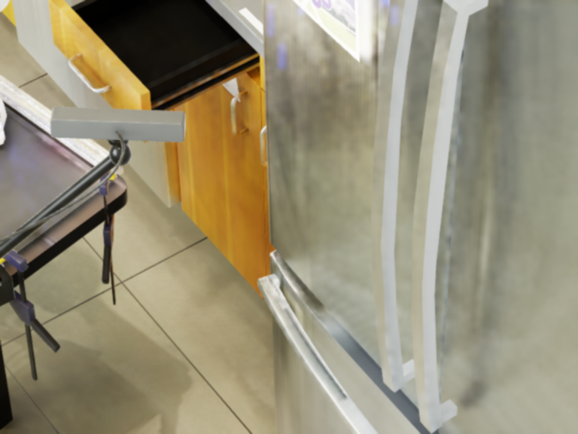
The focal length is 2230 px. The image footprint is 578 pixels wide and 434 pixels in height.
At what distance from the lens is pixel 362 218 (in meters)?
3.233

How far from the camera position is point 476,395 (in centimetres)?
318.2

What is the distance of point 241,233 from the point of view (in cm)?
425.7

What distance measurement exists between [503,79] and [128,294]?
1.890 meters

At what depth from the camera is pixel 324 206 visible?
131.15 inches

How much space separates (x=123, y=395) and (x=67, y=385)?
0.372 ft

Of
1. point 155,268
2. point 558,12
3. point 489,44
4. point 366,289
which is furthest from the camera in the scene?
point 155,268

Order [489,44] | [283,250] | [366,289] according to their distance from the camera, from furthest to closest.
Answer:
[283,250] > [366,289] > [489,44]

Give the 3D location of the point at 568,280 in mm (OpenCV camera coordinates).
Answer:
(350, 80, 2791)

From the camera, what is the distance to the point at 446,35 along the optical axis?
8.619 ft

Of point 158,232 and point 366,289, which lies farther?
point 158,232

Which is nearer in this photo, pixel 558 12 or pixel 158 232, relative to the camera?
pixel 558 12

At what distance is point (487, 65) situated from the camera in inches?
106.89

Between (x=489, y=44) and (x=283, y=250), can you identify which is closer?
(x=489, y=44)

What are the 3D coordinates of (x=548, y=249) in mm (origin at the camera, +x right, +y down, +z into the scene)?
(326, 41, 2799)

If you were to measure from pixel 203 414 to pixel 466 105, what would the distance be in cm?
159.6

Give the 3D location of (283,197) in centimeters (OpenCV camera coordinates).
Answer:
(-0.9, -3.1, 345.7)

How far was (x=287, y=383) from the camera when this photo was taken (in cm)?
382.0

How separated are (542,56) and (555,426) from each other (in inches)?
24.83

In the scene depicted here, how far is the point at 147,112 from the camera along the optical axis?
2915 millimetres

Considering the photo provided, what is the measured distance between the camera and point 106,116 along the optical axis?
9.531 ft

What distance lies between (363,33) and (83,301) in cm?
164.0

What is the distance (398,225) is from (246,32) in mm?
729
